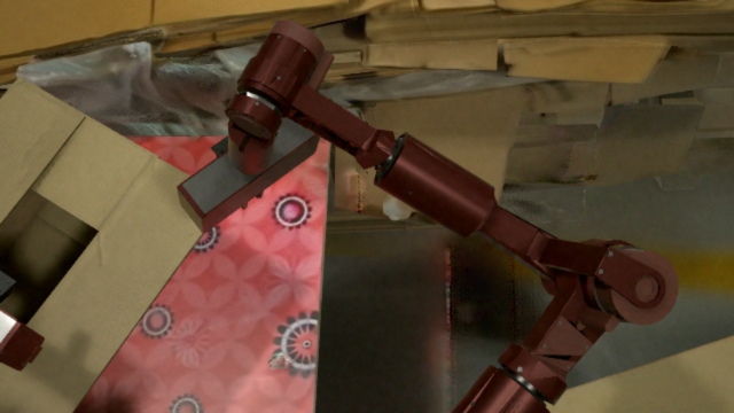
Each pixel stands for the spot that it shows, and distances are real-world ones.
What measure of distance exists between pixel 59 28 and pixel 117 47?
0.120 m

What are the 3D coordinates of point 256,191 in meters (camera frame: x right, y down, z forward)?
(-0.124, -0.017, 1.066)

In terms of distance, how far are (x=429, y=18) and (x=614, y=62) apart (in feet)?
0.967

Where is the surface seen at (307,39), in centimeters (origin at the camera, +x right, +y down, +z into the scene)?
(-5.5, -15.4, 88.2)

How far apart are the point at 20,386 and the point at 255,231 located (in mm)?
463

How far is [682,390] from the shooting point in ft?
3.654

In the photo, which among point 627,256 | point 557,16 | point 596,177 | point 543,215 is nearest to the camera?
point 627,256

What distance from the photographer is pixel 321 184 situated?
1546 mm

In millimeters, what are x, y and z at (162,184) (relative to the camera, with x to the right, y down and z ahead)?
(-273, -30, 1274)

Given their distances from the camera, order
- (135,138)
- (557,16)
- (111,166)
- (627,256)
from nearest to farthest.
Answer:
1. (627,256)
2. (111,166)
3. (557,16)
4. (135,138)

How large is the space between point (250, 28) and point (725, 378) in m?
0.816

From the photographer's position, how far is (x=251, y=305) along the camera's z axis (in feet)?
4.834

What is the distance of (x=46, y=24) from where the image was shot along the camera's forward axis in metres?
1.480

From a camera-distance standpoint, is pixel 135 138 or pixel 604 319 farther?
pixel 135 138

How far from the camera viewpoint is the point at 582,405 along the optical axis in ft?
3.670

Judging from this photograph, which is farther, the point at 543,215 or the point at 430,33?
the point at 543,215

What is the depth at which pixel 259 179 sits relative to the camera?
1.025m

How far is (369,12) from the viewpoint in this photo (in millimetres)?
1428

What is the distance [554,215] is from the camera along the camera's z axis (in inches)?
88.69

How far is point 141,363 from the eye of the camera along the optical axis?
4.762 ft

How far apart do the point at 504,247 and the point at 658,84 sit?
0.848 metres

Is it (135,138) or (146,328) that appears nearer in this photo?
(146,328)

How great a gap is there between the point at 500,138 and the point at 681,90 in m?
0.331
